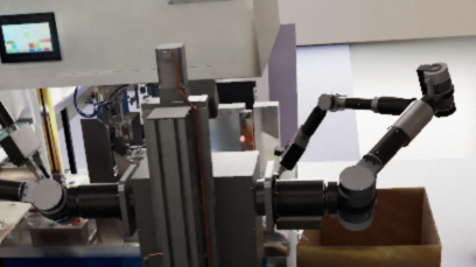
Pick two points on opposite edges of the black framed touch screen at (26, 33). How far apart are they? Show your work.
Real span ≈ 13.9 cm
Opposite edges: (25, 14), (28, 61)
Span in the image = √((28 - 25)² + (61 - 14)²) = 47 px
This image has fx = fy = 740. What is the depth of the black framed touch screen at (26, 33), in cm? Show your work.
Distance from the camera = focal length · real span / span in the image = 740 · 13.9 / 47 = 218.9 cm
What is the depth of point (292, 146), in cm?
220.0
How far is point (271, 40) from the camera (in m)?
2.525
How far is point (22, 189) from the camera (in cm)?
191.3
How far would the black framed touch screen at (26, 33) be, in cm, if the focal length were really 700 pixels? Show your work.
Distance from the camera = focal length · real span / span in the image = 700 · 13.9 / 47 = 207.0 cm
